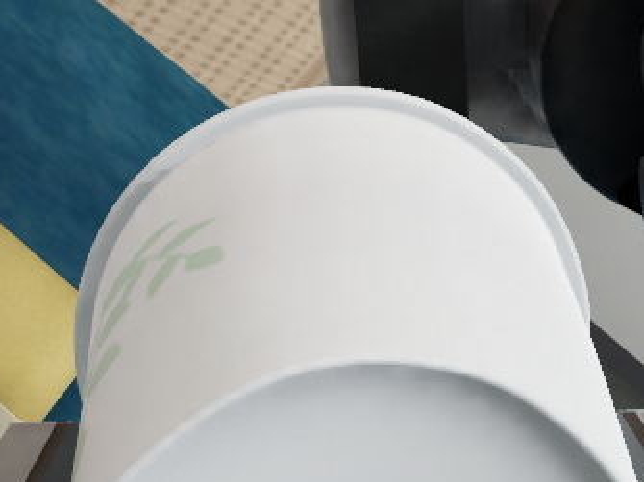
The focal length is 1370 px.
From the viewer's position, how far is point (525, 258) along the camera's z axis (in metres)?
0.150

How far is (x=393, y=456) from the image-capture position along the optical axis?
4.54 inches

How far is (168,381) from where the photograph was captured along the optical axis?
120mm

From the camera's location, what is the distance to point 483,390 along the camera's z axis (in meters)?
0.114

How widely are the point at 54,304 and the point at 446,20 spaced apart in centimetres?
29.2

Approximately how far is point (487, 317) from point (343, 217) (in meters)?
0.024

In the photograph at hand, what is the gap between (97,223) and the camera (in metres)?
0.721

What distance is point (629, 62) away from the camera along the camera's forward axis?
0.294m

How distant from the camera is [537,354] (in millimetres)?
122

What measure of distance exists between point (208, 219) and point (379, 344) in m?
0.049

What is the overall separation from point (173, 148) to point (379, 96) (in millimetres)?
29

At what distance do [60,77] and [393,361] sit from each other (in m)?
0.750

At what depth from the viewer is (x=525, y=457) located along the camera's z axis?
11.6 centimetres

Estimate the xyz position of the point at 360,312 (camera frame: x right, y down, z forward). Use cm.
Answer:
(0.3, 0.6, 11.8)

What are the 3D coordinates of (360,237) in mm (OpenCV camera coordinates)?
(4, 0, 136)

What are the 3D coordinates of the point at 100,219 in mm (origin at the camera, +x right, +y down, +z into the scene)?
(-117, -11, 727)

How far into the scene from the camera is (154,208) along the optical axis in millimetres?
178
